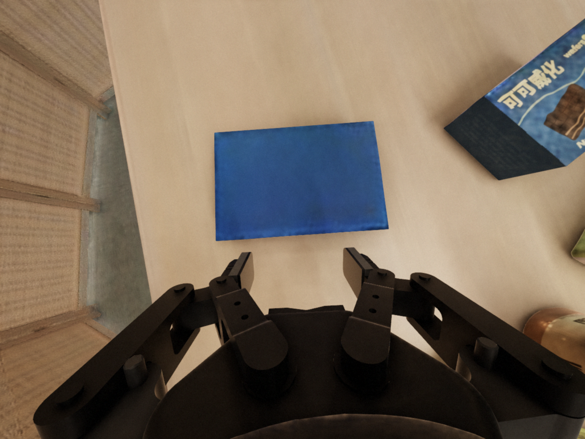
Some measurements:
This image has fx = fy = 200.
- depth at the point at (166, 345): 7.8 centimeters
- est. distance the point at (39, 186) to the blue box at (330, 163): 119.6 centimeters
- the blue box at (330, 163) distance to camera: 19.0 centimeters
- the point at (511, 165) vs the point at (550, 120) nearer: the point at (550, 120)
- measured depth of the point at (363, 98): 24.0 centimeters
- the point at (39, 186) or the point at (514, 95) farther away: the point at (39, 186)
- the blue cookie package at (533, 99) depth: 17.2 centimeters
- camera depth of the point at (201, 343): 21.5 centimeters
